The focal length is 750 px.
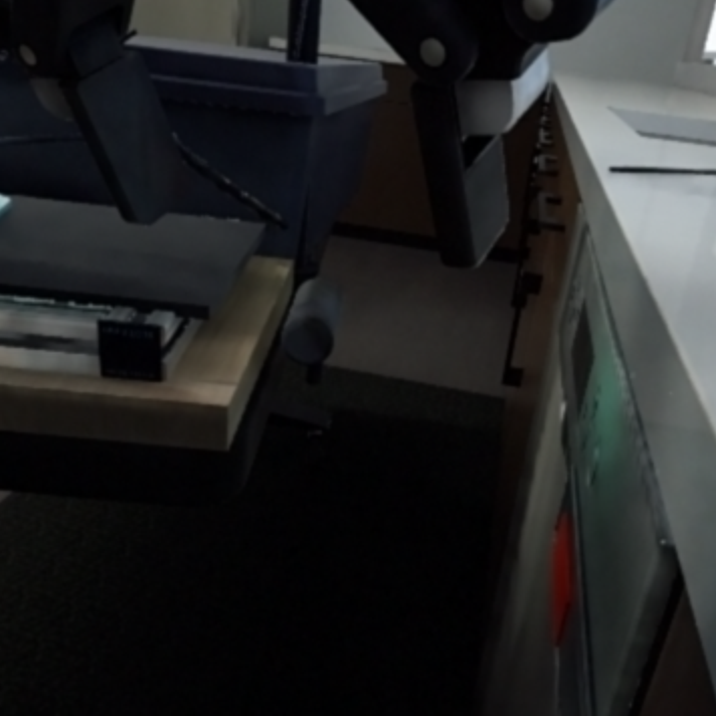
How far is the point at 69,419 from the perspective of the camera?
46.1 cm

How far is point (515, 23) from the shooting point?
0.366ft

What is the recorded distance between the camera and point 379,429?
6.360 ft

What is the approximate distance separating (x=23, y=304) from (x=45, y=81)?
13.17 inches

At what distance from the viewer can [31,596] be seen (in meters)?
1.287

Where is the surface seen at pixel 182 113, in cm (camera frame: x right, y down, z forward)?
(-15.6, -21.8, 68.9)

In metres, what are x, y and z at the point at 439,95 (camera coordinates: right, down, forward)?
(0.014, -0.044, 0.129)

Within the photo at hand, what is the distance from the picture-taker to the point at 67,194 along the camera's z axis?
74.5cm

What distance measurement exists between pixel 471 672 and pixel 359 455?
27.27 inches

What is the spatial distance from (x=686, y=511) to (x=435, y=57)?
13.8cm

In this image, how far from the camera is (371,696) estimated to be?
1.142 metres

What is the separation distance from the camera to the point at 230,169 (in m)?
0.706

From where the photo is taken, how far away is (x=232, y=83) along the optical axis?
669 millimetres
